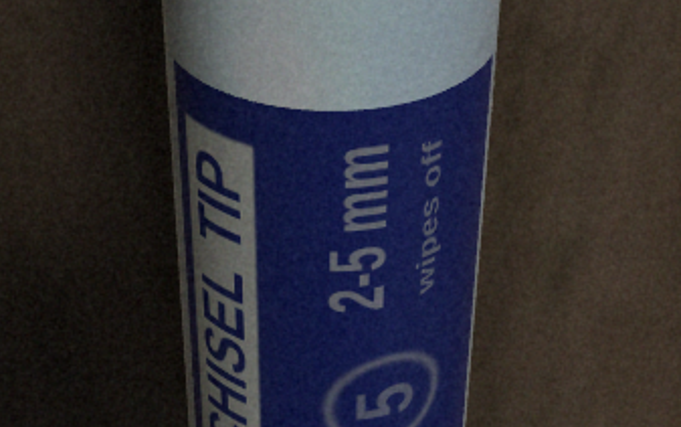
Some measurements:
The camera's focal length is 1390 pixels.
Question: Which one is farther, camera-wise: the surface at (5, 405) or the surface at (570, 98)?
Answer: surface at (5, 405)

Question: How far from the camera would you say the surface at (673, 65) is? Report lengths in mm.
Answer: 119

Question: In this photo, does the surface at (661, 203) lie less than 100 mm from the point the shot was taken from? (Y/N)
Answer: N.

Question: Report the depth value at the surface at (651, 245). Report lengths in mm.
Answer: 132

